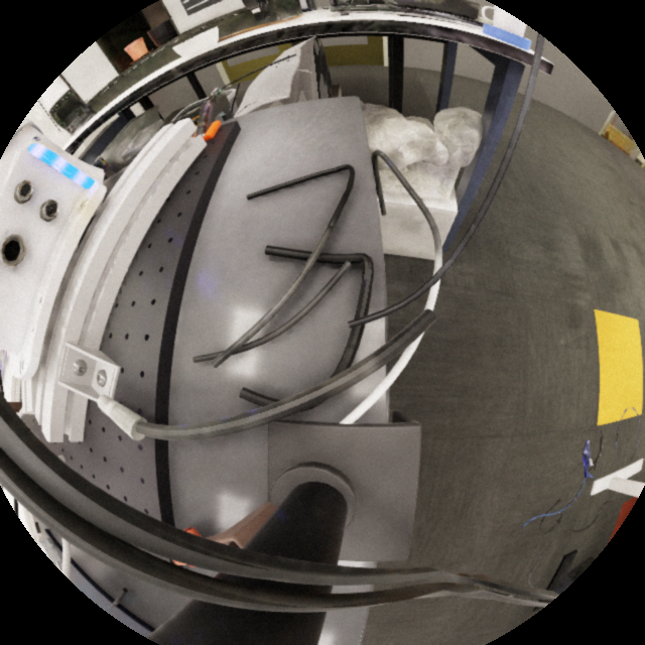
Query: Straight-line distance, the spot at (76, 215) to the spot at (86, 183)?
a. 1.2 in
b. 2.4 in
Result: a
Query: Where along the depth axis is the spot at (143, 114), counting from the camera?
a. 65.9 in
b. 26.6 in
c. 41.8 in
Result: b
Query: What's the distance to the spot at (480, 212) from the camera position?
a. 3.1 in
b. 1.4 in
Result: a
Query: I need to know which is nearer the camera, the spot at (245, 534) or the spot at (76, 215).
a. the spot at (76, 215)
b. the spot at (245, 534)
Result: b
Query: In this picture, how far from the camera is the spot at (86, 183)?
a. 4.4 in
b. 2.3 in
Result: a
